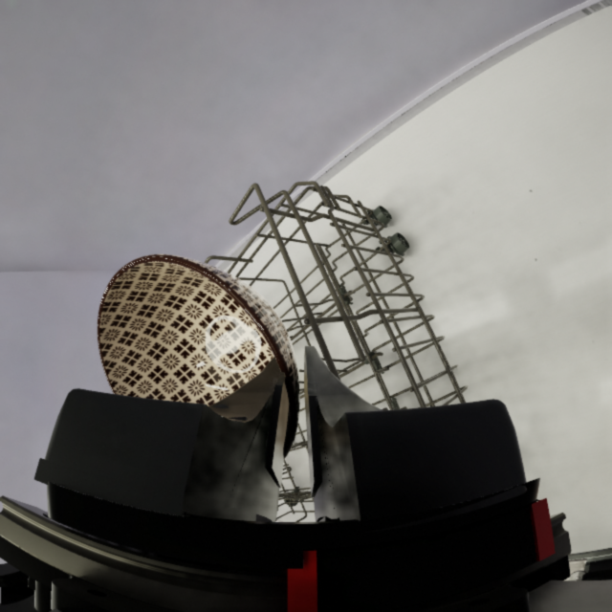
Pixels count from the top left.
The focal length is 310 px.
[request] I'd like the distance from the camera to the surface at (535, 144). In inches, please.
[reply] 10.8
[request] Does the surface at (204, 146) appear closer to the camera than the surface at (403, 436) in this picture? Yes or no?
[reply] No.
[request] Out of the surface at (357, 343) and the grey metal dish rack at (344, 297), which is closer in?
[reply] surface at (357, 343)
[request] Determine whether the surface at (316, 274) is positioned farther from the camera than the surface at (377, 185). Yes or no?
[reply] Yes.
